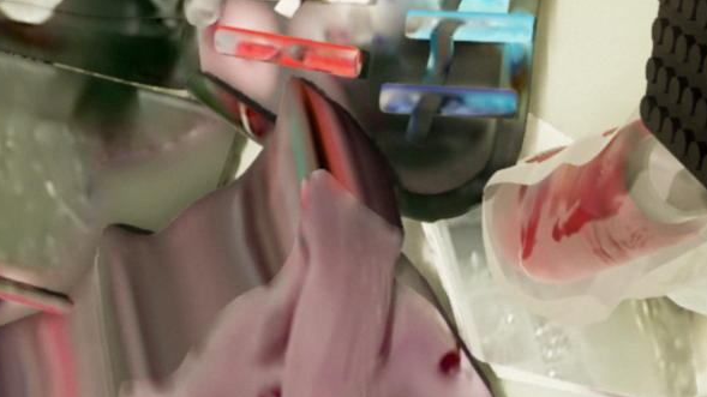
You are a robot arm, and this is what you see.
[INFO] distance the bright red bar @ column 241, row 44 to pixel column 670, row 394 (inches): 8.6
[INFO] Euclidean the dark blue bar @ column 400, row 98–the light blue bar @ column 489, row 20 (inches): 1.7
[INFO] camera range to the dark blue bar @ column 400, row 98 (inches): 14.6
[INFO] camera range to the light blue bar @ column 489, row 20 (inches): 14.6
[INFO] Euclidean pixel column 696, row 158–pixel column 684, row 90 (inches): 0.3
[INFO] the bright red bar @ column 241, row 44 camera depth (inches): 15.5
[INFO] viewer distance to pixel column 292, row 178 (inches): 14.1
